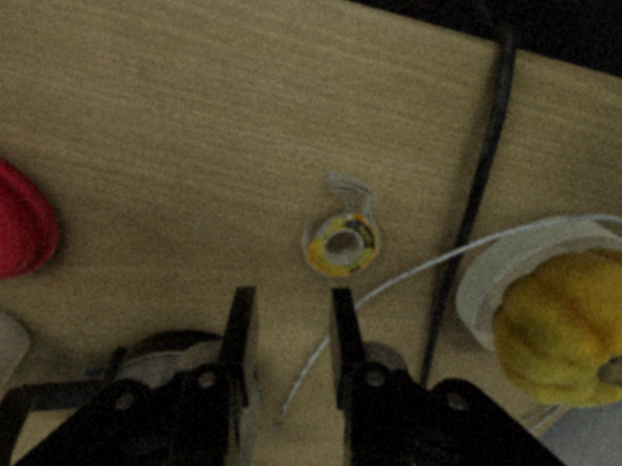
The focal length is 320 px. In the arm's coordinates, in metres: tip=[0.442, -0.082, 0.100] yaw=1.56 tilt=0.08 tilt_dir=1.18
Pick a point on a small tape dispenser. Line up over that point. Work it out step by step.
Small tape dispenser: at (358, 205)
Going straight down, the gripper lands at: (282, 189)
Offset right in the image ≈ 0.049 m
Offset up in the image ≈ -0.005 m
Image right, in the arm's axes = (cos(yaw), sin(yaw)) = (cos(1.56), sin(1.56)) = (0.011, 1.000)
Image up, in the arm's axes = (-sin(yaw), cos(yaw)) = (-1.000, 0.011)
Move = offset right × image right + offset up × image up = 0.049 × (0.011, 1.000) + (-0.005) × (-1.000, 0.011) = (0.006, 0.049) m
Target = tip + move = (0.442, -0.082) + (0.006, 0.049) = (0.448, -0.033) m
Distance to move = √(0.006² + 0.049²) = 0.049 m
Lined up before the move (within 0.02 m)? 0.049 ≥ 0.02, so no
